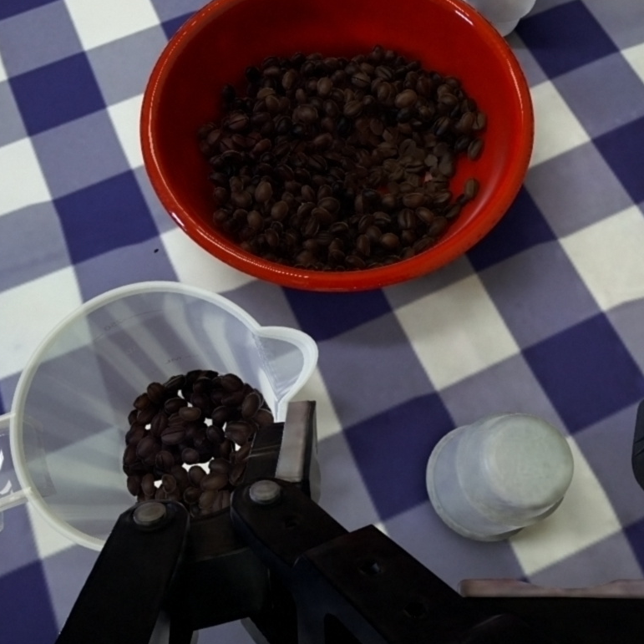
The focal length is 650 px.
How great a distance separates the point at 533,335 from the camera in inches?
11.47

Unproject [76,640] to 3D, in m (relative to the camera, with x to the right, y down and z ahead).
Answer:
(-0.031, 0.040, 0.084)

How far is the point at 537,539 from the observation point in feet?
0.864

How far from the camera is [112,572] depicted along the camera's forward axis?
0.095 m

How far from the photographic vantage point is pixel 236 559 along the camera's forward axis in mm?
108

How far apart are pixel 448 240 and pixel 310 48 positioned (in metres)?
0.140

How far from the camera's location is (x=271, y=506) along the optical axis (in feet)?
0.364

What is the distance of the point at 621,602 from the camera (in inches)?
3.54

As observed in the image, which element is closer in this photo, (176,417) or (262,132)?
(176,417)

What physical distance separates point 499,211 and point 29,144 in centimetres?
23.7

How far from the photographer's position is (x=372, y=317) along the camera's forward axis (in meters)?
0.295

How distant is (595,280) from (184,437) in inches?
7.75

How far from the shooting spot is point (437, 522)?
0.266 meters

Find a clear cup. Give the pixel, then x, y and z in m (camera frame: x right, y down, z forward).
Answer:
(56, 448), at (-0.088, 0.042, 0.218)

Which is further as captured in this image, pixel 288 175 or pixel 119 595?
pixel 288 175

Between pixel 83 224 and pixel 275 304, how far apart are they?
0.340 ft

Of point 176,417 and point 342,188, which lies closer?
point 176,417

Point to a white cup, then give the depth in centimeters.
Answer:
[494,492], 20.4 centimeters

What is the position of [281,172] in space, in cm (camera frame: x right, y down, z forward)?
(-1.8, -6.7, 28.8)

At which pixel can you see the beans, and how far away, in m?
(190, 438), 0.265 m
